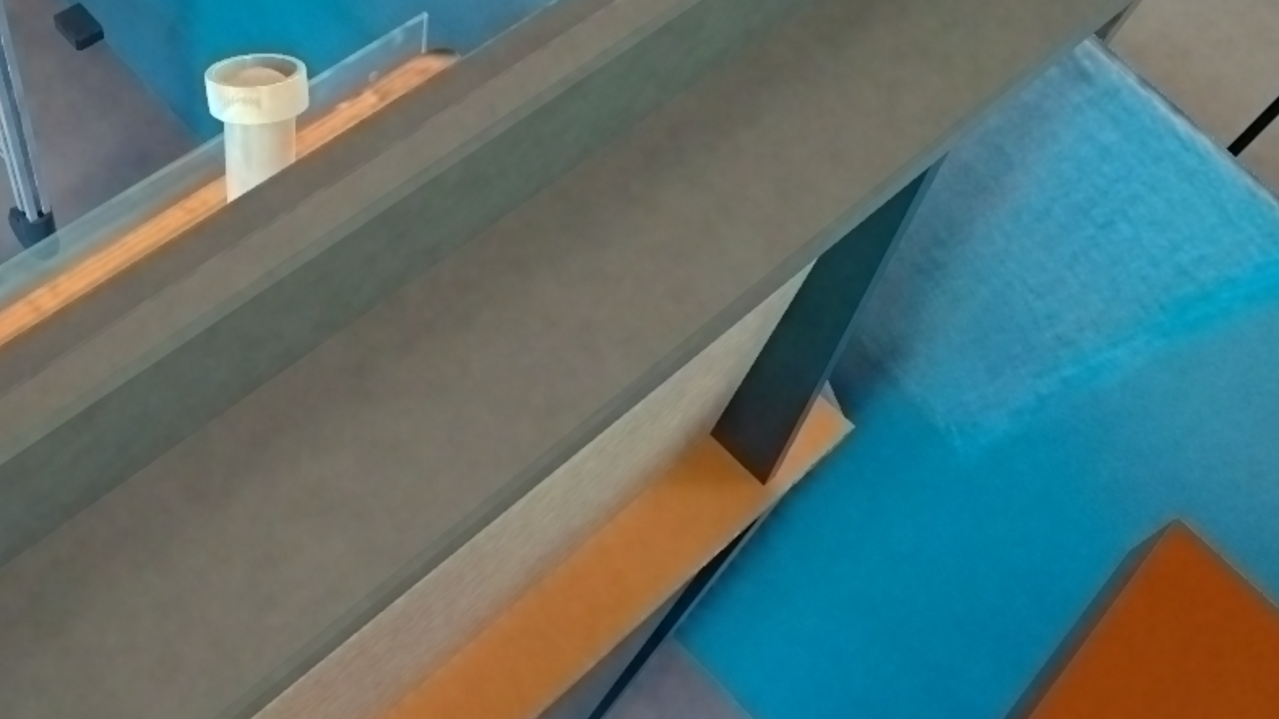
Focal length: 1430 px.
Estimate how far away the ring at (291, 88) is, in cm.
55.2
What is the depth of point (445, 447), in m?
0.241
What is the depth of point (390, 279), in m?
0.245
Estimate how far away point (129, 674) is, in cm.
21.6
